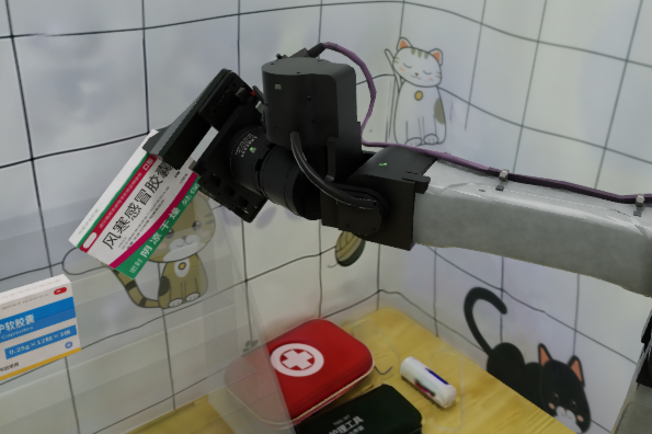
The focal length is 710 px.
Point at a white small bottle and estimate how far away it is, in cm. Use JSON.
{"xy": [418, 377], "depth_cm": 97.5}
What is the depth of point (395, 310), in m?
1.149
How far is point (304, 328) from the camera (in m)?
1.020
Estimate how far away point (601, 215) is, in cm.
48.9
